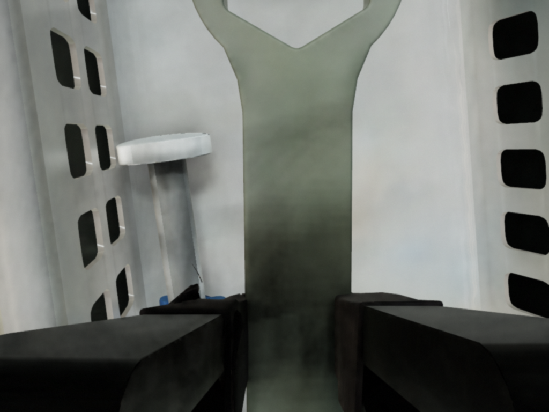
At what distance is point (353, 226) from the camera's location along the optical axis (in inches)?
10.75

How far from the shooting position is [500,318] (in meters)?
0.07

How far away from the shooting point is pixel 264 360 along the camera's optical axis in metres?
0.12

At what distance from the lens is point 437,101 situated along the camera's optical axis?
0.901 ft

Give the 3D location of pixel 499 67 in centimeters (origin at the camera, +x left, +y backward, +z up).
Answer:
(-8.8, -25.4, 5.4)

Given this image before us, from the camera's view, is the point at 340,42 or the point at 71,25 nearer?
the point at 340,42

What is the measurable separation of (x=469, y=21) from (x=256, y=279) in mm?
193

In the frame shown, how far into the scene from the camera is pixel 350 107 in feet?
0.36

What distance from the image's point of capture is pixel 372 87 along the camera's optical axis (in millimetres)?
269

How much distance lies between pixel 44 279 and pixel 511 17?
0.23 metres

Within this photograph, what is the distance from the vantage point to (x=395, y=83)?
0.27 metres

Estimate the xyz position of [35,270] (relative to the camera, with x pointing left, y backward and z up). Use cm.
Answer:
(5.3, -14.4, -1.4)

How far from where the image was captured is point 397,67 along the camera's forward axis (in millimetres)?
270

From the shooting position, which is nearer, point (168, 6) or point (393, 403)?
point (393, 403)

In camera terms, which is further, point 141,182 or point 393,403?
point 141,182

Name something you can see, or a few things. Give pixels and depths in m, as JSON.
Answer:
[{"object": "grey bolt", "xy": [180, 243], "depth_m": 0.237}, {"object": "pale green toy", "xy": [290, 185], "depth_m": 0.113}]

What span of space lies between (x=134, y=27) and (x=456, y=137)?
0.14 metres
